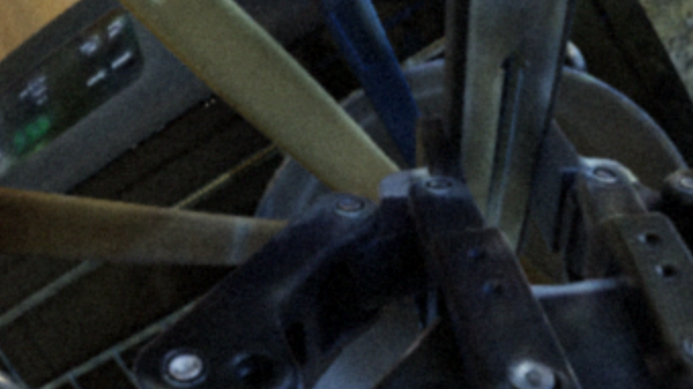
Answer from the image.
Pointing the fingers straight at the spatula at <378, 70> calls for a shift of 2.6 cm to the left and 0.1 cm up.
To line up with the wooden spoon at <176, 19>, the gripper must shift left.
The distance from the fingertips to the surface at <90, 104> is 31.5 cm.
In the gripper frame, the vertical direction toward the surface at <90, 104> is down.
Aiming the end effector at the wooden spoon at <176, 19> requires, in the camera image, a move up.
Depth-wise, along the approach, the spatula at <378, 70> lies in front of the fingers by 5.8 cm.
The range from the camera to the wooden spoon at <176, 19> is 18.8 cm.
